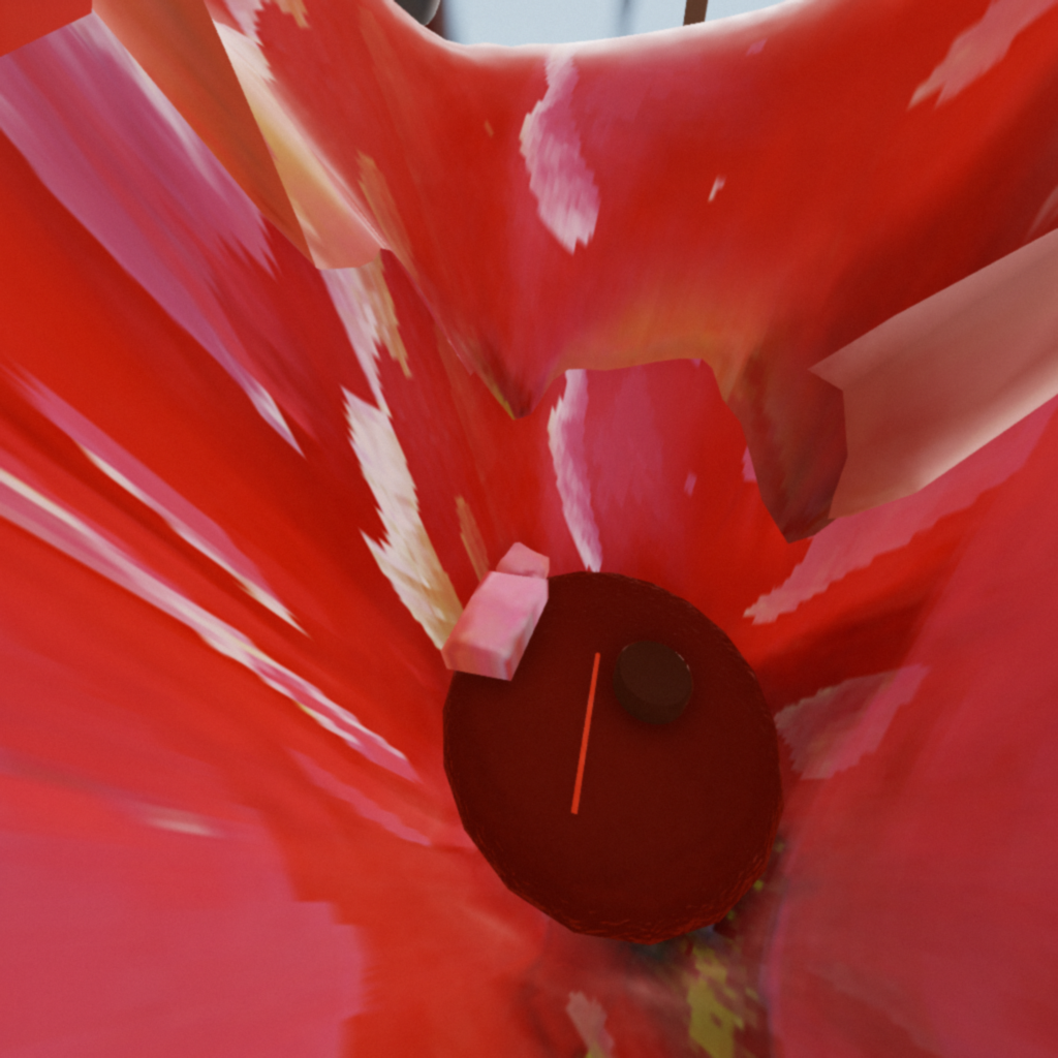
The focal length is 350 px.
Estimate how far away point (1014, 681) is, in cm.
8.7
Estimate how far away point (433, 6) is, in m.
0.250
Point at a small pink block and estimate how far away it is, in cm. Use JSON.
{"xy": [511, 617], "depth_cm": 15.3}
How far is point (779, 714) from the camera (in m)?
0.164
